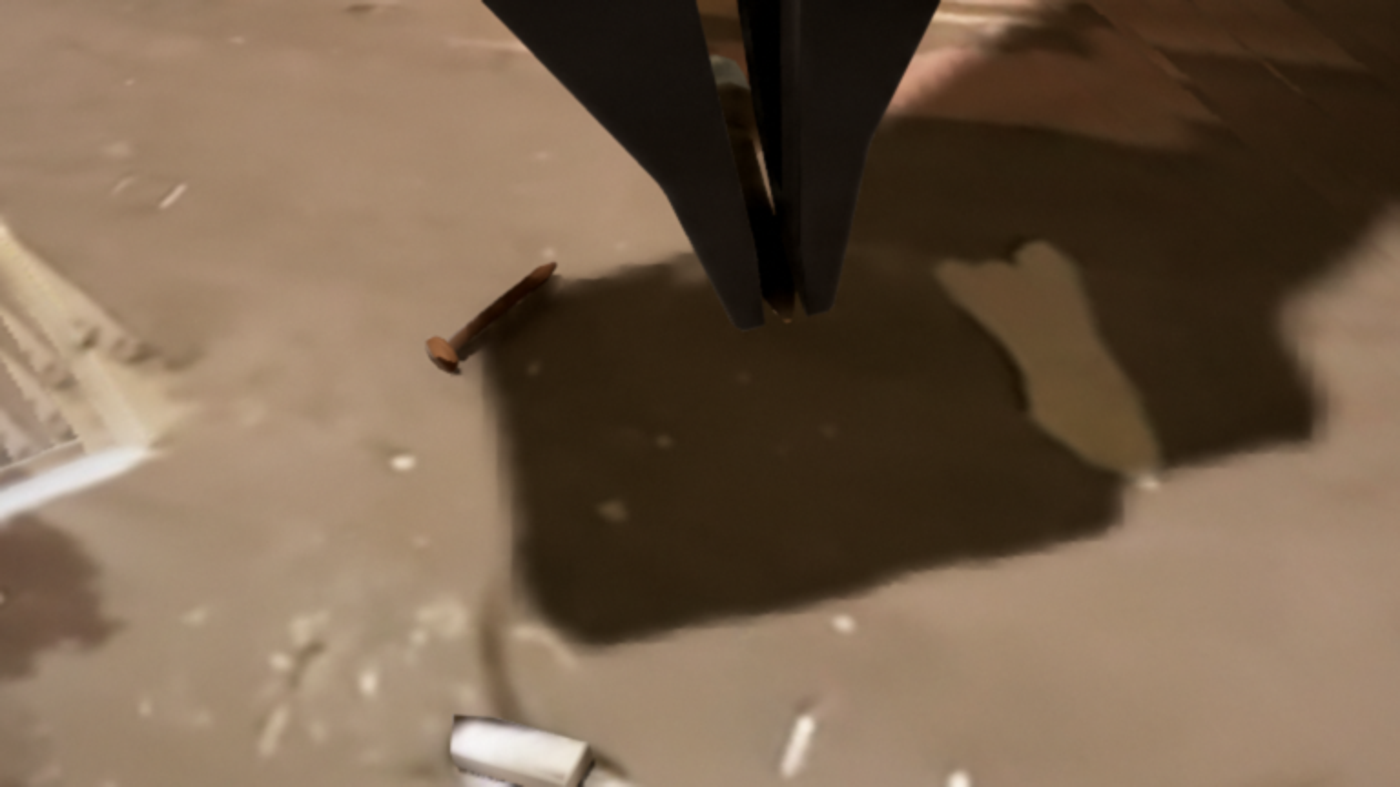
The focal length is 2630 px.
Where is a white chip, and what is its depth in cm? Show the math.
Position in the image: (518, 751)
Opposite edges: (452, 736), (584, 772)
Apparent size = √((584 − 452)² + (772 − 736)²) = 137 px
Real size ≈ 1.7 cm
Depth = focal length × real size / apparent size = 2630 × 1.7 / 137 = 32.6 cm
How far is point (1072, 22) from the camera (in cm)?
42.1
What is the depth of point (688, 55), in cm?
25.5
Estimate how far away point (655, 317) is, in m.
0.38
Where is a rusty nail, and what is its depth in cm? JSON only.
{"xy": [442, 359], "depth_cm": 37.9}
